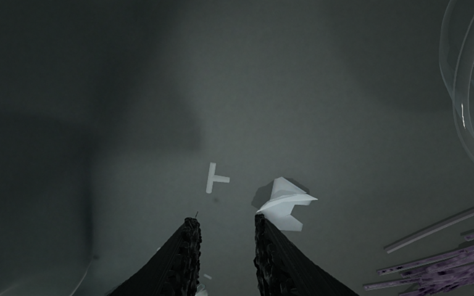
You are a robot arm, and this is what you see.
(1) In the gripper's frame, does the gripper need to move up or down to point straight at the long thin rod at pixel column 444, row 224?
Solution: down
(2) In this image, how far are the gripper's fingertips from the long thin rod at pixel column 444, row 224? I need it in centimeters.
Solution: 15.6
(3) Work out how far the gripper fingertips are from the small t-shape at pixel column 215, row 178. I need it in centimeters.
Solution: 4.8
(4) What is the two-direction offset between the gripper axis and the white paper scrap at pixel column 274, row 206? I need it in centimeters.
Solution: right by 2.9 / down by 2.6
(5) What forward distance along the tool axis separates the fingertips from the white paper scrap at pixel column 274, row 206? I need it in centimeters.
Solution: 4.6
